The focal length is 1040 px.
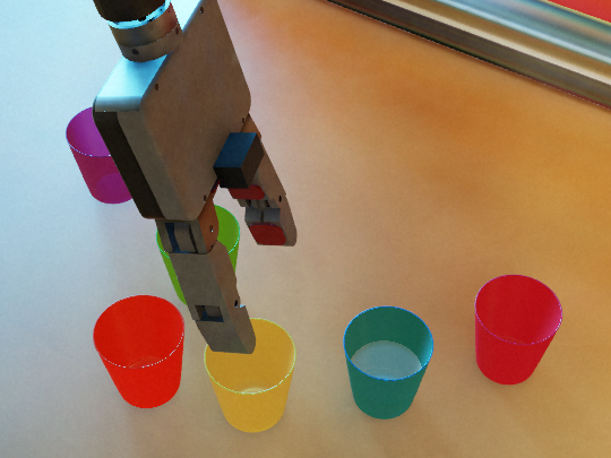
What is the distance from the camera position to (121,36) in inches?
28.37

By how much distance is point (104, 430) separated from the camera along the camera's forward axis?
3.070 ft

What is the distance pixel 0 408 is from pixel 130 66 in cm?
38.2

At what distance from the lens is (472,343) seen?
995 millimetres

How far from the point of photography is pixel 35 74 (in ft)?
4.104

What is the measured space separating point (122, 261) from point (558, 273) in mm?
442

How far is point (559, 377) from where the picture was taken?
97.0 cm

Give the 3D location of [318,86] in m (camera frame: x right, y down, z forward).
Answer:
(0.015, -0.169, 1.238)

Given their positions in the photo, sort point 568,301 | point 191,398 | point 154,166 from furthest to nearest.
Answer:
point 568,301 → point 191,398 → point 154,166

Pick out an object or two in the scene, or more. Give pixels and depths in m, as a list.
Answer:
- red plastic cup (120, 331): 0.945 m
- teal plastic cup (381, 348): 0.943 m
- pinkish-red plastic cup (523, 318): 0.973 m

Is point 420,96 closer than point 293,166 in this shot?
No

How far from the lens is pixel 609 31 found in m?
1.221

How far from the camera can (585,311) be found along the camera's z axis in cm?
102.0

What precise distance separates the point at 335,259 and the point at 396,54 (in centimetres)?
33.5

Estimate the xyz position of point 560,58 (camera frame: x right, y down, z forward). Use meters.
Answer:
(0.301, -0.202, 1.221)

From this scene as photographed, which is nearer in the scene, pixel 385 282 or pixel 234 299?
pixel 234 299

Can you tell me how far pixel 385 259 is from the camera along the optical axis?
41.89 inches

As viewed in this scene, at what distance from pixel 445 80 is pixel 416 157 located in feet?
0.450
